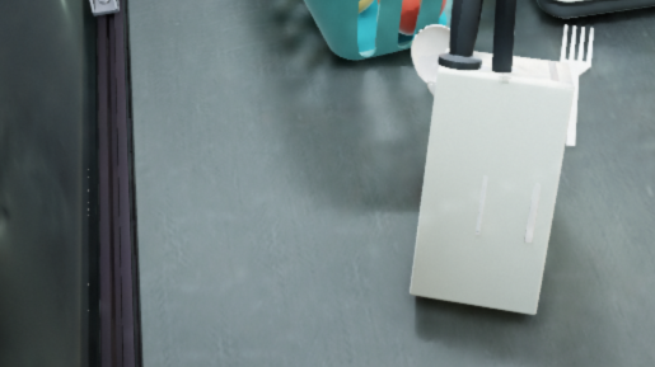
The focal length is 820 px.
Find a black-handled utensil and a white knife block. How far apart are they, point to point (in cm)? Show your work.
Black-handled utensil: at (466, 32), depth ≈ 42.5 cm
White knife block: at (505, 113), depth ≈ 43.0 cm
Difference in the image plane ≈ 4.7 cm
Depth difference = 43.0 - 42.5 = 0.5 cm
Distance = √(difference in the image plane² + depth difference²) = √(4.7² + 0.5²) = 4.7 cm
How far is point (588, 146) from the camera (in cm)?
56.8
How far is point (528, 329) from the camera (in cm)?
49.2
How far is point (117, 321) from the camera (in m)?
0.490
